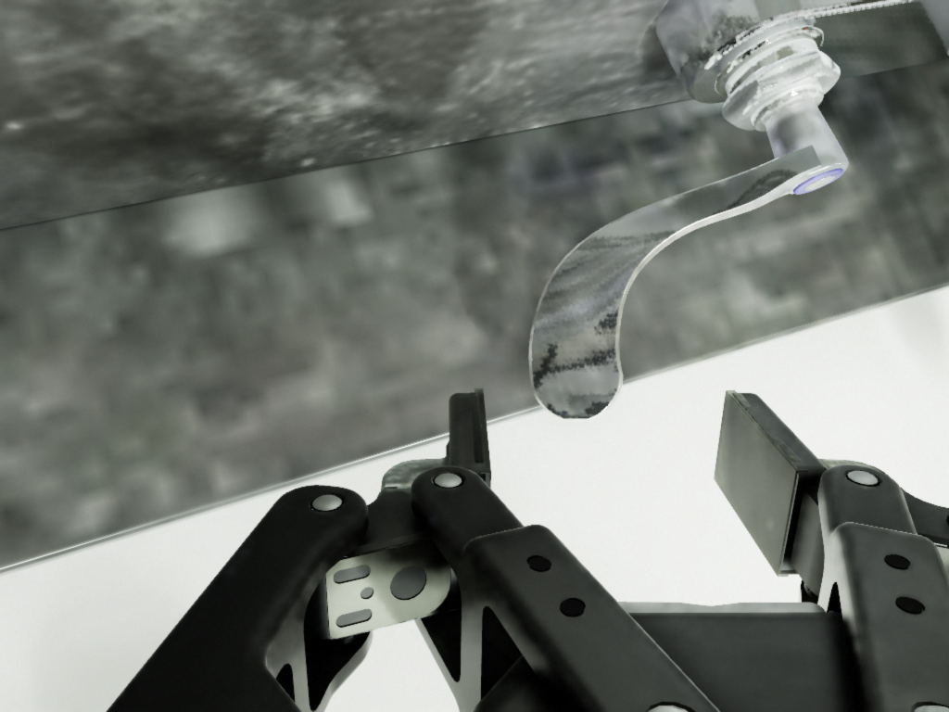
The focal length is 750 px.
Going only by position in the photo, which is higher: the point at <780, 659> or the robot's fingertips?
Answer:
the robot's fingertips
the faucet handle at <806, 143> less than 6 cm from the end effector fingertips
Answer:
nope
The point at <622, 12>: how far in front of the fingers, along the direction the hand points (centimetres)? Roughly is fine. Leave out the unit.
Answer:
9
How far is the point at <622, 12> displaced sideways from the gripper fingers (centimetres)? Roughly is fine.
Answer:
right: 2
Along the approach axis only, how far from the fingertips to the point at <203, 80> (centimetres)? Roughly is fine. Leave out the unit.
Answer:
5
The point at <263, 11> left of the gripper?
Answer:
yep
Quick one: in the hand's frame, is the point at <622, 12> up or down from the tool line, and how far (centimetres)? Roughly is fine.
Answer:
up: 9
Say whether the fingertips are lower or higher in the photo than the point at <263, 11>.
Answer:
lower
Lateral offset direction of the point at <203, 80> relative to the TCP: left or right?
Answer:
left
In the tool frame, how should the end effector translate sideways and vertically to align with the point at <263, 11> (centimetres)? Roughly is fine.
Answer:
left: 8 and up: 9
